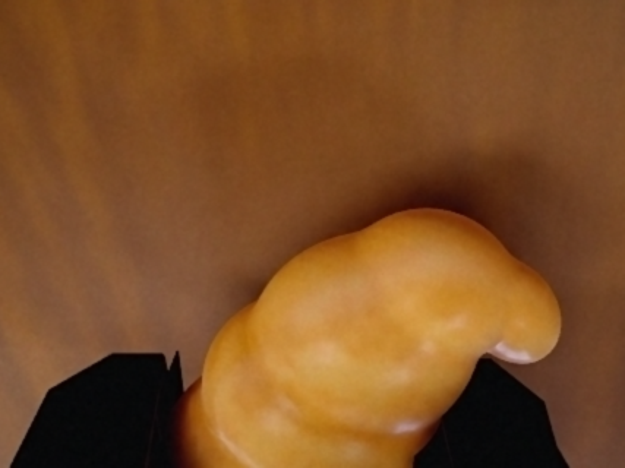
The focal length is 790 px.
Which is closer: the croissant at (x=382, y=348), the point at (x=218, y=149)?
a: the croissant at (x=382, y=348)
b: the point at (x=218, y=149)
a
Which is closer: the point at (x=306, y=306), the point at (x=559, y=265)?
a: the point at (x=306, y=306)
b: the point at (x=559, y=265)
a
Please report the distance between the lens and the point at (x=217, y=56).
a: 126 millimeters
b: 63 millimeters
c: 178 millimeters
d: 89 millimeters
d
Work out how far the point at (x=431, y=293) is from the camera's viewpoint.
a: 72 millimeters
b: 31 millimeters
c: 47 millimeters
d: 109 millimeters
a
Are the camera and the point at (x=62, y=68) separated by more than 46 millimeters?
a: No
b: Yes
b
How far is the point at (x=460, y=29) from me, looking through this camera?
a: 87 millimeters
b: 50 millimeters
a
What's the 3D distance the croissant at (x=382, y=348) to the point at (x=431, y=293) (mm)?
7 millimeters
